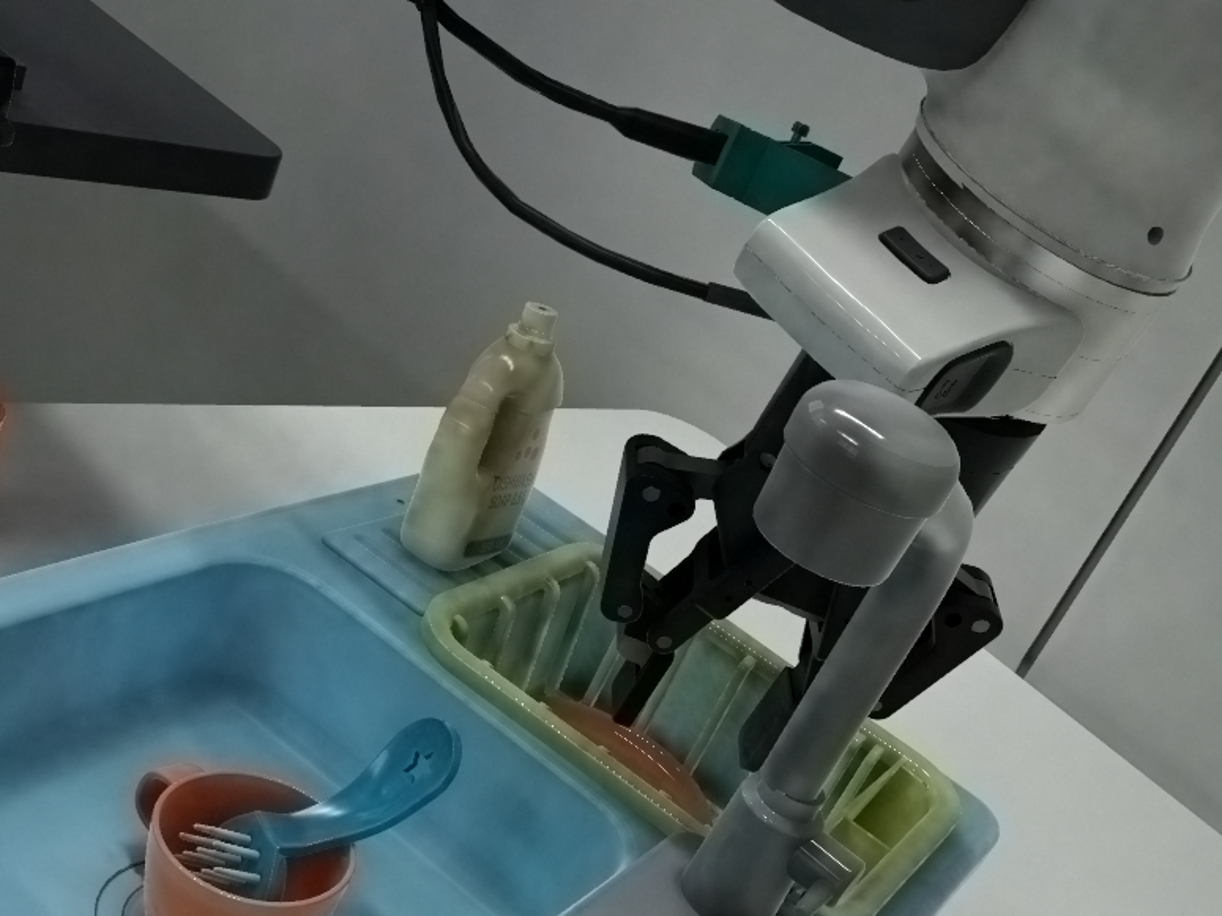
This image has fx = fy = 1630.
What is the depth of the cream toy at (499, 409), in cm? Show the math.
Physical size: about 10.0 cm
Edges: (445, 570), (536, 302)
Size in the image = sqrt((536 - 445)^2 + (570 - 302)^2) = 283 px
Distance = focal length * physical size / size in the image = 1630 * 10.0 / 283 = 57.6 cm
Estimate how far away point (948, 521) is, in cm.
35.2
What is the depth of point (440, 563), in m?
0.584
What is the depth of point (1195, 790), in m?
0.950
